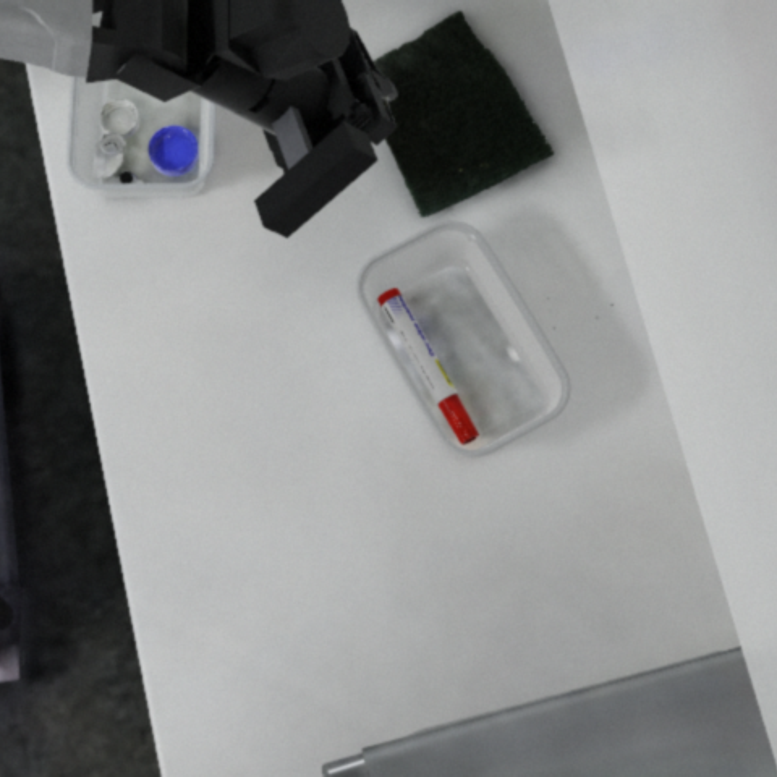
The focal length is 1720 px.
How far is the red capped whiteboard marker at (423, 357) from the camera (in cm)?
135.6
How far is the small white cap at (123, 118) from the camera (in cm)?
145.5
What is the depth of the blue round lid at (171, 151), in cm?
138.3
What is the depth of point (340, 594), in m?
1.285
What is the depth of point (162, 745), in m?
1.257
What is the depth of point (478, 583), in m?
1.284
